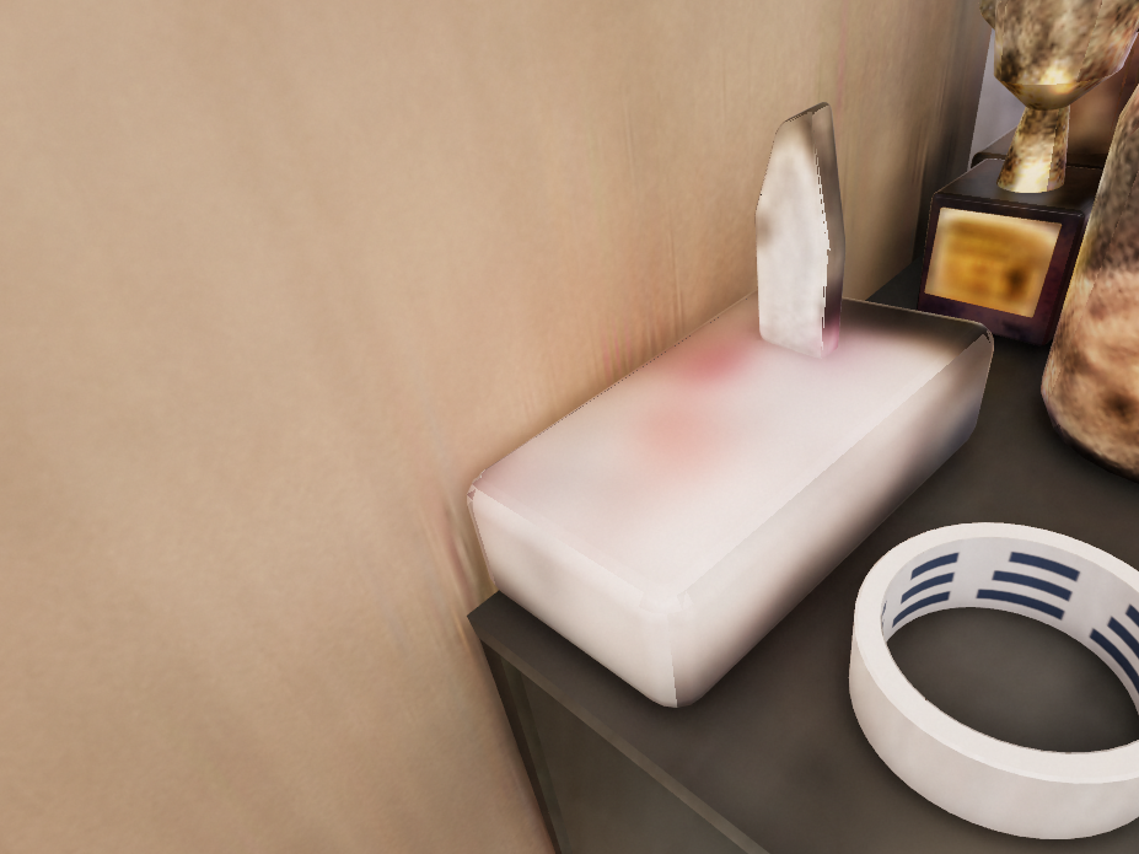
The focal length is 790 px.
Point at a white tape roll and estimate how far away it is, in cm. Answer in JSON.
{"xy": [911, 742], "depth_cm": 22.3}
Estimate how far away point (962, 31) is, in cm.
40.9
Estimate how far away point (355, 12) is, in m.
0.199
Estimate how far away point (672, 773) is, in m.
0.253
